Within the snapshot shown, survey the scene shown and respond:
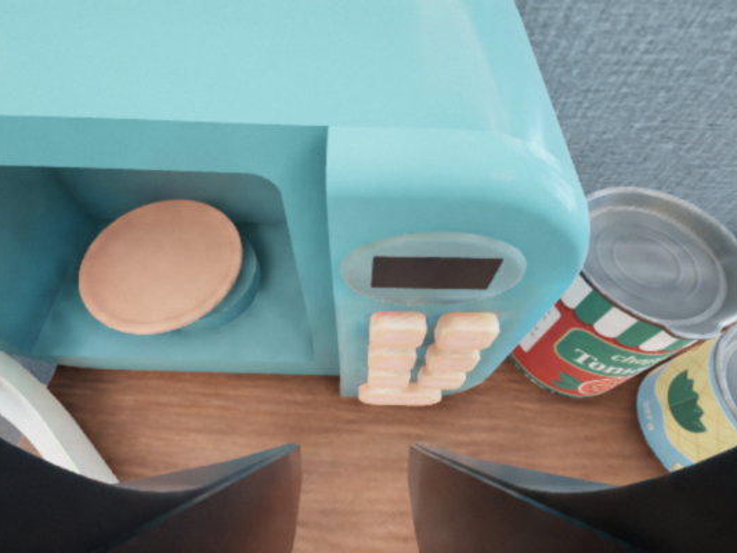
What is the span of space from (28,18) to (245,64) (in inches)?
2.33

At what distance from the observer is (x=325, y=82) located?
0.302 feet

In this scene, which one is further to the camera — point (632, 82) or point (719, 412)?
point (632, 82)

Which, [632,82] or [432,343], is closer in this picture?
[432,343]

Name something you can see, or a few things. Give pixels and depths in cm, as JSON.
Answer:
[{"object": "orange plate", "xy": [148, 245], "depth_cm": 21.2}]

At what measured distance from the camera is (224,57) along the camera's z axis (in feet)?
0.312

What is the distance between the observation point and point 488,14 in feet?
0.375

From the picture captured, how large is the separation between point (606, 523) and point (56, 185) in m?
0.264

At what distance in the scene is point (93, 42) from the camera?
3.77 inches

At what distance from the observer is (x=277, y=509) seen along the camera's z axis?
0.238 feet

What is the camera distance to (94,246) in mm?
208

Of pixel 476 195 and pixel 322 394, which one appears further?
pixel 322 394

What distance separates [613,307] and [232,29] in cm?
14.9

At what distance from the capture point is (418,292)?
0.114 meters

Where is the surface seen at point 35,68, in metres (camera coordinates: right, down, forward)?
(-0.074, -0.046, 0.090)

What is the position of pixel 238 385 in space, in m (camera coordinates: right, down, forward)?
(-0.067, 0.056, 0.213)

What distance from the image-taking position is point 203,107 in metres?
0.086

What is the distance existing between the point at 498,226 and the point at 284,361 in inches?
5.44
